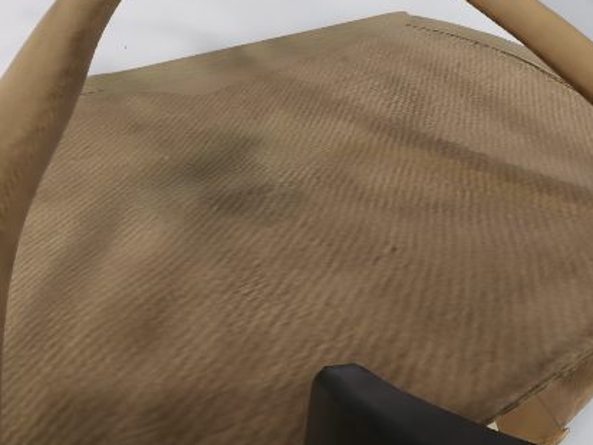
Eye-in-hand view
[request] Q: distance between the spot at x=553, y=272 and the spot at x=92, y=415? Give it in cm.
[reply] 10.2 centimetres.
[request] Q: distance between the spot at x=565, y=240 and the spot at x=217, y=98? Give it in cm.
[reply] 17.9 centimetres.
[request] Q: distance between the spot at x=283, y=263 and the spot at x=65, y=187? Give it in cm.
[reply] 10.0 centimetres.
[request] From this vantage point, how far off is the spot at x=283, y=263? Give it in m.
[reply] 0.138 metres.
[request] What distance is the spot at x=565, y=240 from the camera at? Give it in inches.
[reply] 5.3 inches.
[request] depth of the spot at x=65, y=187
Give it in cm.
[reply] 18.8 centimetres.
